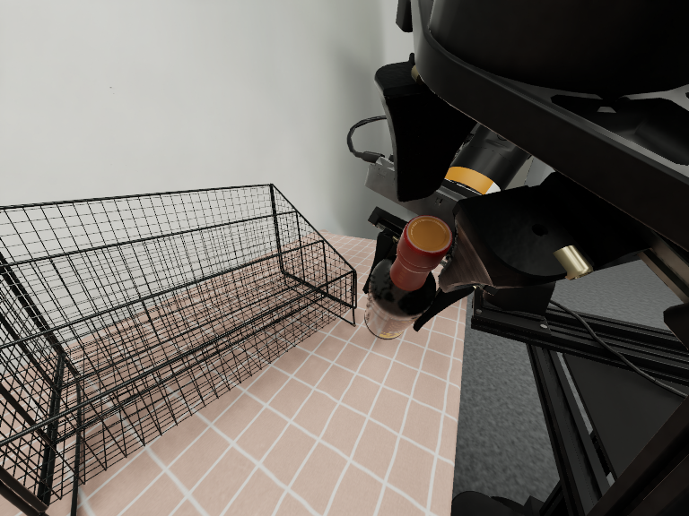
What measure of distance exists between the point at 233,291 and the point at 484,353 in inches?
54.37

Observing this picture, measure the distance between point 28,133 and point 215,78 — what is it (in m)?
0.335

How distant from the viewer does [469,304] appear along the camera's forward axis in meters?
1.737

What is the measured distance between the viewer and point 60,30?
321mm

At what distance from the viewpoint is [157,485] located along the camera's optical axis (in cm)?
21.4

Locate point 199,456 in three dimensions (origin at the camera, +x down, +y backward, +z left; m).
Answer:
(0.202, -0.235, 0.147)

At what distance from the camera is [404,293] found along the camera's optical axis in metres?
0.189

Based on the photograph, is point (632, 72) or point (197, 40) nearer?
point (632, 72)

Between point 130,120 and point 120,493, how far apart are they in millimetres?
519

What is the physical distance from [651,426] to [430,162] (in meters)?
0.433

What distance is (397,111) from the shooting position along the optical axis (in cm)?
9.2

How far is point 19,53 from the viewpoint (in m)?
0.296

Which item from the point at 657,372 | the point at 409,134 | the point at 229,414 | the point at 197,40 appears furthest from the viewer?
the point at 197,40

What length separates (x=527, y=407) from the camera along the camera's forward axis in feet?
3.349

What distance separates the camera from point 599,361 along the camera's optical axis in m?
0.362

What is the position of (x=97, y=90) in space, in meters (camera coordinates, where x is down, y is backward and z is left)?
(-0.261, -0.360, 0.386)

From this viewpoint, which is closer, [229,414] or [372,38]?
[229,414]

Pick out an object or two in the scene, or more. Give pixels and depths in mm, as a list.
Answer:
- seasoning bottle (405, 305): 194 mm
- black wire rack (52, 433): 218 mm
